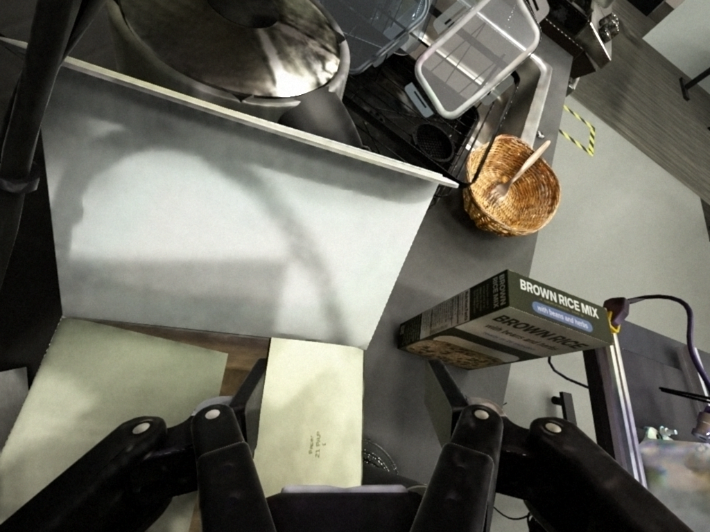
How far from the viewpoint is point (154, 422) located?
0.093 metres

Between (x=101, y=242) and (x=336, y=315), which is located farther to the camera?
(x=336, y=315)

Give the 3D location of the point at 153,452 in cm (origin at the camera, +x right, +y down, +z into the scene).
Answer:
(-5.6, 5.2, 8.8)

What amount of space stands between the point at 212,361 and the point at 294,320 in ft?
0.157

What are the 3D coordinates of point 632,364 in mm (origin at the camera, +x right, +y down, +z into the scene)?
(558, 197, 635)

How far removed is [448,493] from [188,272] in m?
0.136

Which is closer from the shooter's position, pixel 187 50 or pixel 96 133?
pixel 96 133

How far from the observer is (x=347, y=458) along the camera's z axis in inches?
6.32

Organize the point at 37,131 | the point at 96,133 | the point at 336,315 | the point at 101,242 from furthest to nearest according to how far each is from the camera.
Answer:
1. the point at 336,315
2. the point at 101,242
3. the point at 96,133
4. the point at 37,131

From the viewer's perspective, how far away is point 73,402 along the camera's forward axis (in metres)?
0.139

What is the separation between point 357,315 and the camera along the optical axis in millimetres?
179

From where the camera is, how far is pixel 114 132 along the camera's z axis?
116 mm

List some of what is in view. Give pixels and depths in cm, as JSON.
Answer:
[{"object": "brown wicker basket", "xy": [508, 165], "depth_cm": 58.8}, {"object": "metal fork", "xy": [504, 188], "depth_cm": 55.4}, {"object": "plastic lid", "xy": [486, 41], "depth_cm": 47.6}]

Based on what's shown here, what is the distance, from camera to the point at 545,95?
794 mm

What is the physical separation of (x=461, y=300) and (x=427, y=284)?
14.5 centimetres

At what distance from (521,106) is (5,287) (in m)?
1.035

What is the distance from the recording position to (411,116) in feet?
1.777

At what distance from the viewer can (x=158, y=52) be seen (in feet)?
0.437
